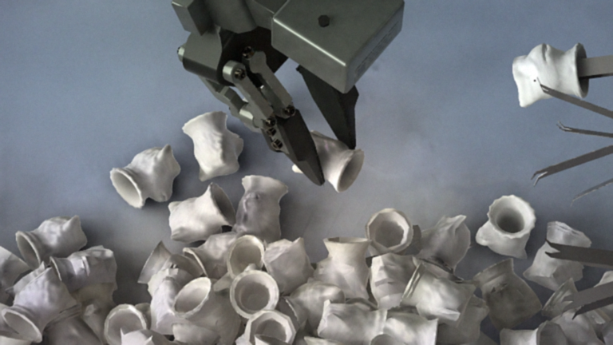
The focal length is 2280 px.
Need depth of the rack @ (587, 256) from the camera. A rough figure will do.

98cm

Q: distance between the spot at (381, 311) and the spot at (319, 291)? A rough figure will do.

3cm

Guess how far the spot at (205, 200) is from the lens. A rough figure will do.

118cm

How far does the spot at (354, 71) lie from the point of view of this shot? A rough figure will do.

104cm

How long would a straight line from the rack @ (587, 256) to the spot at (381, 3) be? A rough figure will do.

15cm

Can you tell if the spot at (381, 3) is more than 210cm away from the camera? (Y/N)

N

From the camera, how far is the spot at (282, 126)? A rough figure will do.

112cm

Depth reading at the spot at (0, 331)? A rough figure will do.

115cm

